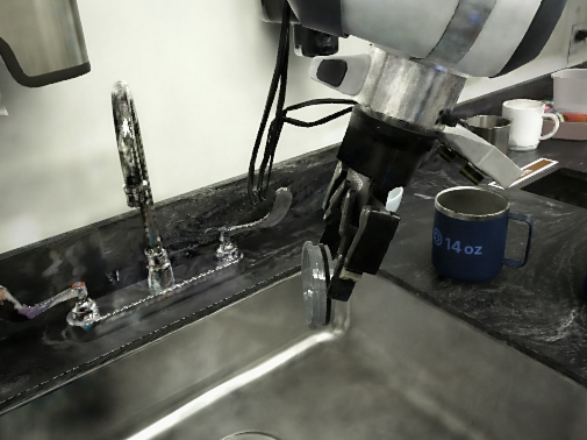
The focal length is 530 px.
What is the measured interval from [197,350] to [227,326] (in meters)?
0.051

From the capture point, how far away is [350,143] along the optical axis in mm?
471

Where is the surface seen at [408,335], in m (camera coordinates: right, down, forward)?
(0.154, 0.155, 0.726)

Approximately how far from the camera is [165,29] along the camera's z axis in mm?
661

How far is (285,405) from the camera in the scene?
719 millimetres

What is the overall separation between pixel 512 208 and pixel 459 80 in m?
0.502

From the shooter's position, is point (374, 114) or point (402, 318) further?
point (402, 318)

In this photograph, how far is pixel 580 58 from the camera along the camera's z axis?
1337 millimetres

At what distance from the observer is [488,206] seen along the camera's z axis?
717 millimetres

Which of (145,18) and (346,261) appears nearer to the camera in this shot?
(346,261)

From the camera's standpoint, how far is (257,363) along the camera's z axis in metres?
0.768

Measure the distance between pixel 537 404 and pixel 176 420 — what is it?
0.433 m

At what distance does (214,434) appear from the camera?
0.684 metres

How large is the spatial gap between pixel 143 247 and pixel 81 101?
21.3 centimetres

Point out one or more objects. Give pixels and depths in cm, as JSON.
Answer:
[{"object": "white mug", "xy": [521, 130], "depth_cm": 108.4}, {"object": "translucent plastic tub", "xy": [584, 98], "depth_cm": 111.7}, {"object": "lidded plastic container", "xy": [573, 130], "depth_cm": 113.2}, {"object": "clear lid", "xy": [319, 279], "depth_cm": 50.2}, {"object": "dark blue cup", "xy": [473, 239], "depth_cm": 65.8}, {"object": "faucet spout", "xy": [130, 162], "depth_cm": 47.5}]

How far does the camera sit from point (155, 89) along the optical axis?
0.678m

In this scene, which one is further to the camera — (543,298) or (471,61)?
(543,298)

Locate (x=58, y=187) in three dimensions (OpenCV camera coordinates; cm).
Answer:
(-29.2, -4.0, 64.2)
